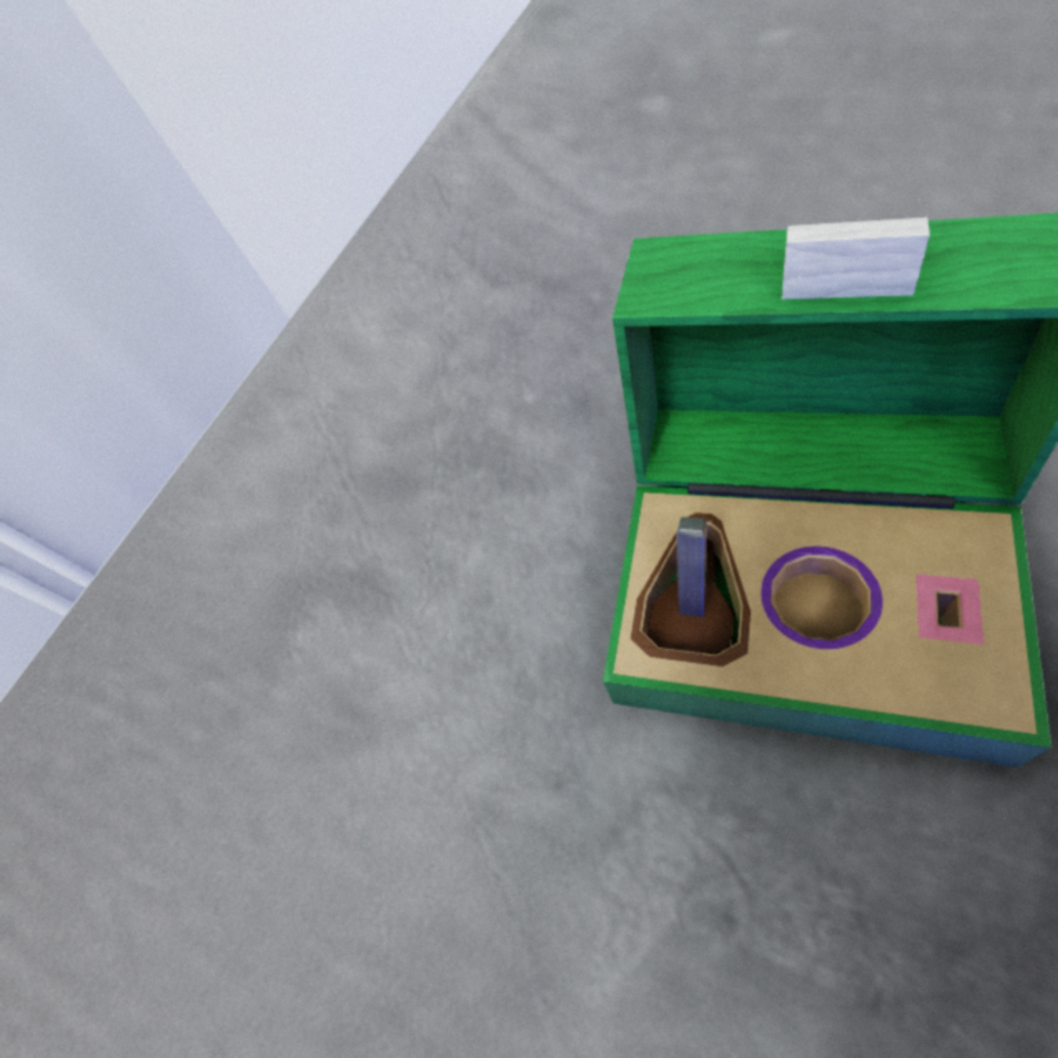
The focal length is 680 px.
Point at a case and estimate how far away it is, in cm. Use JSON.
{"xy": [847, 546], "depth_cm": 21.2}
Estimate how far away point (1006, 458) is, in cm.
21.2
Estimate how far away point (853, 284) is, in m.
0.166
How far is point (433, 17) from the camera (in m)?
0.644
